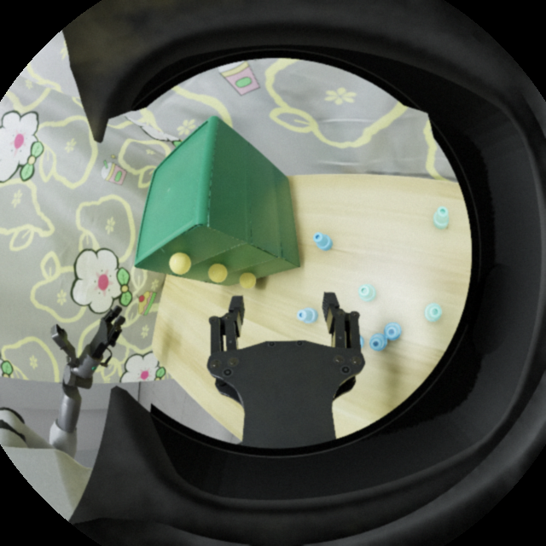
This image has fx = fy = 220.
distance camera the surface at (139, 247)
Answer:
About 32.2 centimetres.
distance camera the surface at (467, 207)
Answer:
About 1.1 centimetres.
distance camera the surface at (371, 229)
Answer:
About 34.2 centimetres.
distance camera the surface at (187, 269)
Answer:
About 29.4 centimetres.
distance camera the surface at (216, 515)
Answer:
About 1.2 centimetres.
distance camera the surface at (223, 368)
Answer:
About 11.3 centimetres.
